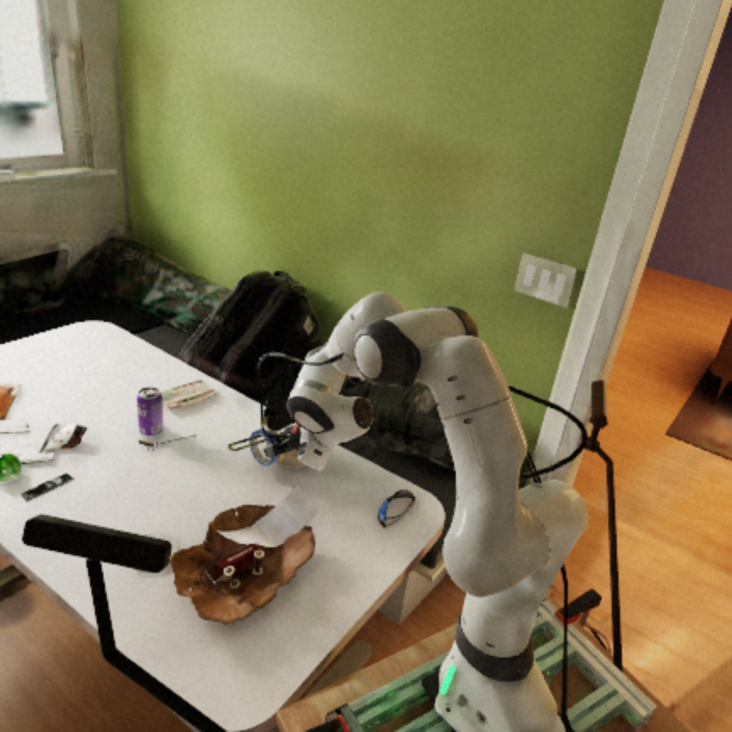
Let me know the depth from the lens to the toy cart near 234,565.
122 centimeters
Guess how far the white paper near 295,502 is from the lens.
135 centimeters
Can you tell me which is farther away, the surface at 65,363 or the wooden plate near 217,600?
the surface at 65,363
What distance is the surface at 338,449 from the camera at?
168 centimeters
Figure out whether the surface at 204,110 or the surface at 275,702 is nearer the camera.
the surface at 275,702
